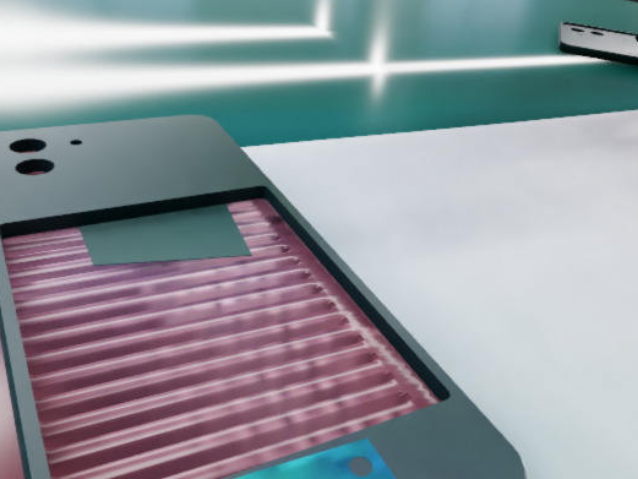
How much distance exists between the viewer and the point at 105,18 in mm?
398

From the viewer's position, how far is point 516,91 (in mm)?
358

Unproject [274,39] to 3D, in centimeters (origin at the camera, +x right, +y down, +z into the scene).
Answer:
(-2.7, -12.2, 39.7)

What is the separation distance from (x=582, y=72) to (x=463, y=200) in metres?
0.225

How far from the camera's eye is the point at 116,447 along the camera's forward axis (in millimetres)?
106

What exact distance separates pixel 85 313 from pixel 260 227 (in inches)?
2.10

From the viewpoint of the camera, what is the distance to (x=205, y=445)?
108 millimetres

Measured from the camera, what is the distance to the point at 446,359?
6.14 inches

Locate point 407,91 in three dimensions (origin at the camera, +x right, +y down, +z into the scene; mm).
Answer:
(46, -78, 340)

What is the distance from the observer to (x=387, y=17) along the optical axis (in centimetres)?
47.5

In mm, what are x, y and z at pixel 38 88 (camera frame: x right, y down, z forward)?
(-127, -68, 292)

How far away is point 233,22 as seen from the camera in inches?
16.57

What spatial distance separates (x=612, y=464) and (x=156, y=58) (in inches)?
11.65

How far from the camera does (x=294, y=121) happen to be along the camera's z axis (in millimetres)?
289

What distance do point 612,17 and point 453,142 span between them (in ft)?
1.233

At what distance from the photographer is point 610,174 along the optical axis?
0.857ft

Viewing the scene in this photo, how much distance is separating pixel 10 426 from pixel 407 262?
115 millimetres

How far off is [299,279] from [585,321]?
0.268 ft
